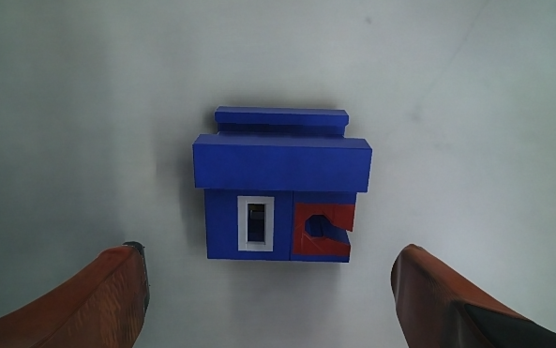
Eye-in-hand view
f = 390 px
I'd like the distance from the camera to the blue boxy toy @ (304,170). Give it in mm. Just the number. Answer: 111
Could you work out the distance between the blue boxy toy @ (304,170) and the surface at (264,71)? Give it in mm. Just the number. Answer: 65
Give the depth of the surface at (541,234) relative to the camera. Give it in mm. Just the number. Answer: 161
Could you estimate how far the surface at (443,84) is from the camera? Give it in mm. Just the number. Answer: 160
Distance of the surface at (495,68) from the lens? Give it in mm. Just the number. Answer: 160
